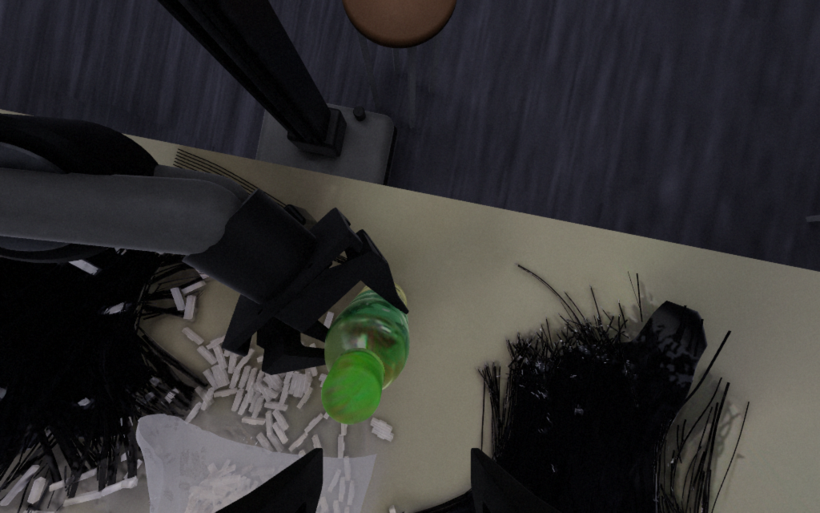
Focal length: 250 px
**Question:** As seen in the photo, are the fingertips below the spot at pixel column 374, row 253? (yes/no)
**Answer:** yes

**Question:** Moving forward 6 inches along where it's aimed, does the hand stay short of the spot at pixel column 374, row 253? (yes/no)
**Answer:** no

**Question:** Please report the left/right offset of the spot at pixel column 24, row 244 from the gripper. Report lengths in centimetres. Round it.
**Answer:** 15 centimetres left

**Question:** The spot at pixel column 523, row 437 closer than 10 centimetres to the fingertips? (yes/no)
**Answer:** no

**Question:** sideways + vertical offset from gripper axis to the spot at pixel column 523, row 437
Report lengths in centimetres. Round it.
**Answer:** 16 centimetres right, 16 centimetres down

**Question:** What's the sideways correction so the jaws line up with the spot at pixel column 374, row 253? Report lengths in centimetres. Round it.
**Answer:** 2 centimetres left

